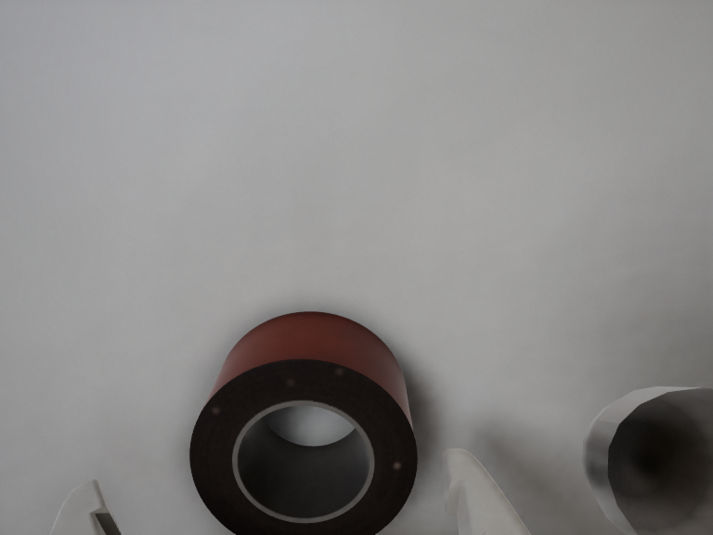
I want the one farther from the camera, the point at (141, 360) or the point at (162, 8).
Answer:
point at (141, 360)
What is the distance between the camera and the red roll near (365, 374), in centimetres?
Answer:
11.0
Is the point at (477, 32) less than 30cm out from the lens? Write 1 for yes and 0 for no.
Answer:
1
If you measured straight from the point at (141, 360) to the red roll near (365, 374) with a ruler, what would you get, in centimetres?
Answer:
5.7
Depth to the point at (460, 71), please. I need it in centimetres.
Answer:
11.8
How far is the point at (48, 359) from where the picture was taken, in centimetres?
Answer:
13.6
